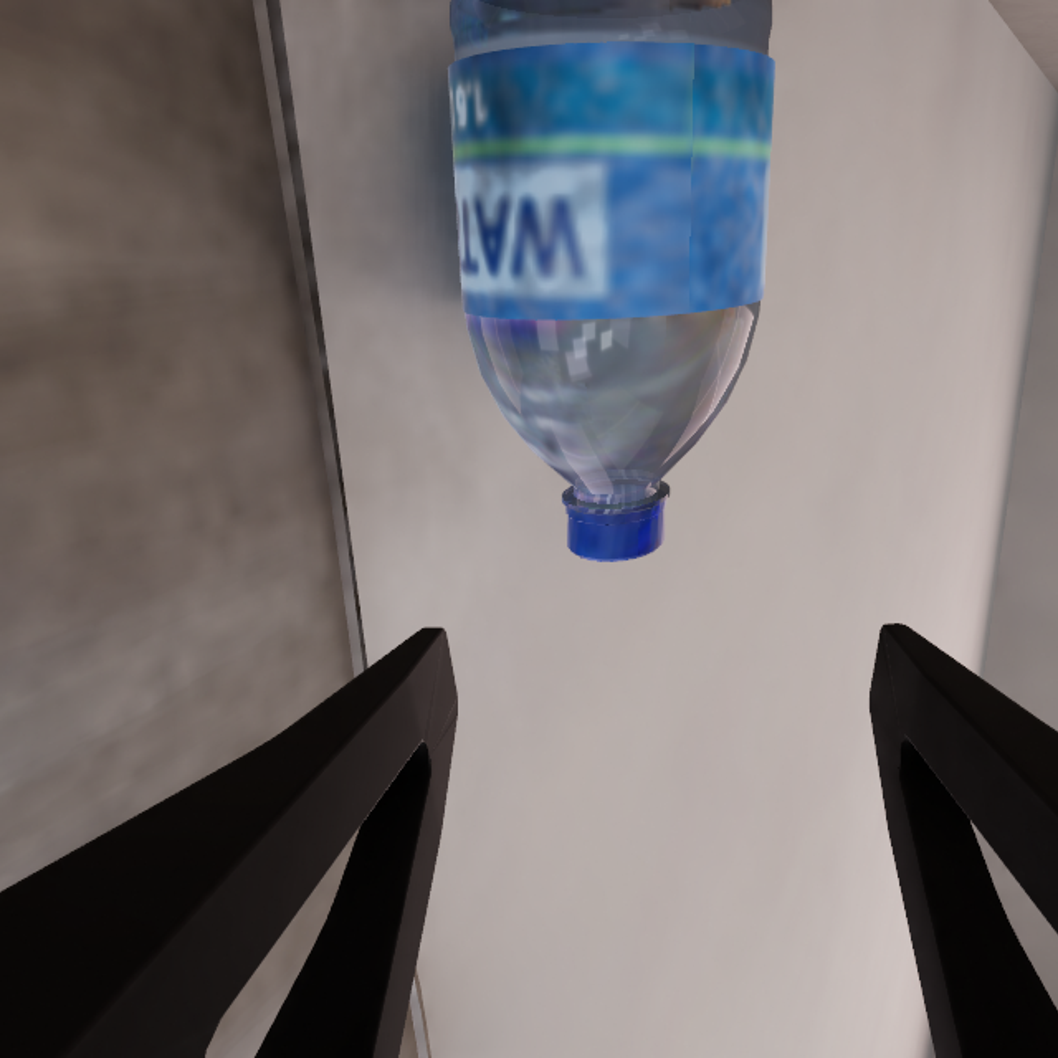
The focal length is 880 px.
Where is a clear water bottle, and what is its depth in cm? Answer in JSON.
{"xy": [554, 230], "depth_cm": 21.6}
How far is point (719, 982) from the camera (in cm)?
61.6
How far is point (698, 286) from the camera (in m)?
0.228
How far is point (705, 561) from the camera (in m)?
0.472
